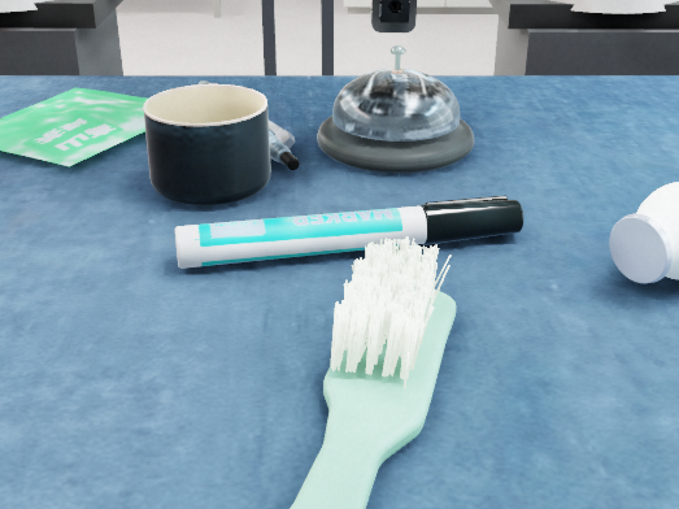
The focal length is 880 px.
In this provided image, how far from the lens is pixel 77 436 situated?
264 millimetres

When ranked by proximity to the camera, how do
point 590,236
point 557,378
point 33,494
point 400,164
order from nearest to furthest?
point 33,494 → point 557,378 → point 590,236 → point 400,164

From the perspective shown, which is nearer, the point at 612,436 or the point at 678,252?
the point at 612,436

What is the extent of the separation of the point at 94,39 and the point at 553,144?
17.51 inches

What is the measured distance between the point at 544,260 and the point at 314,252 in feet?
0.309

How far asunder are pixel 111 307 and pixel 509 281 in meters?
0.153

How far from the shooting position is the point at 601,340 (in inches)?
12.14

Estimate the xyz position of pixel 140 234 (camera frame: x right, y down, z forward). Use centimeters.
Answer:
(-8.6, -0.9, 38.0)

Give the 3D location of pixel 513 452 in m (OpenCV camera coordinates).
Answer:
(0.051, 0.058, 0.258)

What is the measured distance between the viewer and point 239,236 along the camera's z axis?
346 mm

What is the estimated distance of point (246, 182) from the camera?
40.1 cm

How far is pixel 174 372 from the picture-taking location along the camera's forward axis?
29.2 cm

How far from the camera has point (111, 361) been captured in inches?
11.70

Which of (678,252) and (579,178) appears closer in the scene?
(678,252)

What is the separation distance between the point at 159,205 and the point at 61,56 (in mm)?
355

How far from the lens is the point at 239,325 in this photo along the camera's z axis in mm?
317

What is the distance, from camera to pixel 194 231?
34.5 cm

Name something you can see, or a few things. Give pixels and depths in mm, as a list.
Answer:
- silver call bell (378, 130): 434 mm
- black cup (209, 168): 390 mm
- green packet (79, 116): 488 mm
- light green brush (390, 295): 284 mm
